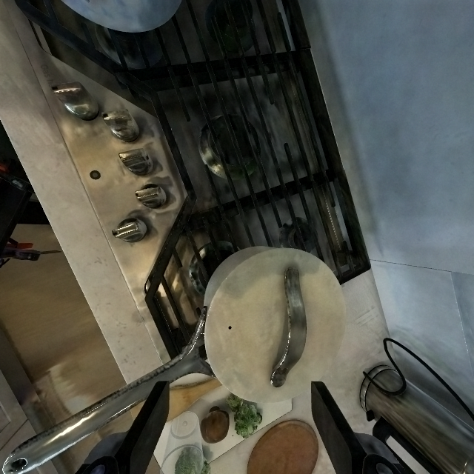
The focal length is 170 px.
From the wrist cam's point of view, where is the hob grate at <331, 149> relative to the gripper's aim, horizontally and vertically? right by 207 millimetres and up by 299 millimetres
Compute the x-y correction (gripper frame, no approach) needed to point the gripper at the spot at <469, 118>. right by 328 millimetres and up by 269 millimetres
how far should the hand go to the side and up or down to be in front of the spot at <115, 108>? left by 223 millimetres and up by 337 millimetres
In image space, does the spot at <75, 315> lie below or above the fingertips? above
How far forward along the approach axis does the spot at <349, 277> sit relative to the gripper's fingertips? about 276 millimetres
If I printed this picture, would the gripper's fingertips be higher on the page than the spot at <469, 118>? no
